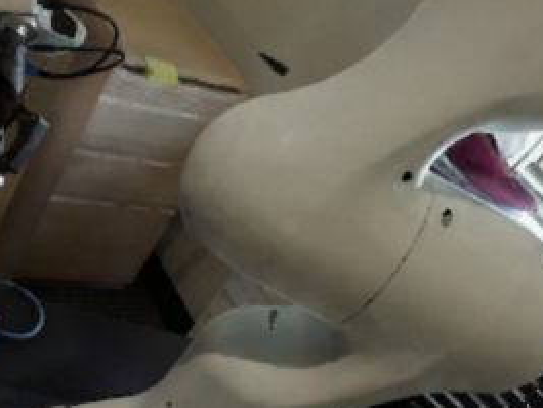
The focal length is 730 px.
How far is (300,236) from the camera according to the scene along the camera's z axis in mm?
427

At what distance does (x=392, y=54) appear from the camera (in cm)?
44.6

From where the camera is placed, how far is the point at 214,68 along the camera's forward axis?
1.80 metres

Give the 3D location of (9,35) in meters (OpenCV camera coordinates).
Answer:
(-0.245, -0.158, 0.675)

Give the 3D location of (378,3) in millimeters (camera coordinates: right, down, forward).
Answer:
(199, -409, 1719)

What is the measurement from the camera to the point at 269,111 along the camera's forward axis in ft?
1.44

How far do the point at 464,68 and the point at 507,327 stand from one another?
0.471 ft

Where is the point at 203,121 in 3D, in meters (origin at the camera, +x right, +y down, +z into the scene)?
(-0.168, -0.189, 1.788)

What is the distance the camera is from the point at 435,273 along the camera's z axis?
440 millimetres

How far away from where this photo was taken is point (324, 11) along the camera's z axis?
1.82 meters

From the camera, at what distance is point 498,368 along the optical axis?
1.520ft

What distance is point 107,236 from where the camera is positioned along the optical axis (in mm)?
1899

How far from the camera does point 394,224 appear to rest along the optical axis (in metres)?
0.43

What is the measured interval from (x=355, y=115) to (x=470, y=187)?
1395 millimetres

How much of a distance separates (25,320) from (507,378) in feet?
1.76
